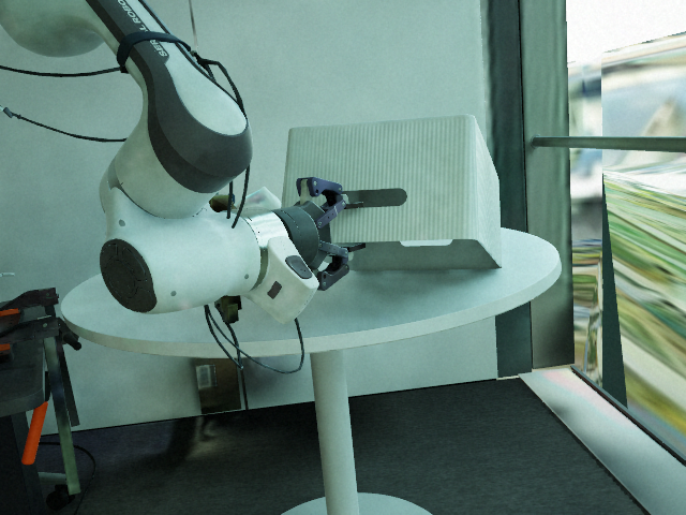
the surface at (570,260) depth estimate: 8ft
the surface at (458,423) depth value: 7ft
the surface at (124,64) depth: 2ft
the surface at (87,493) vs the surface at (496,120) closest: the surface at (87,493)
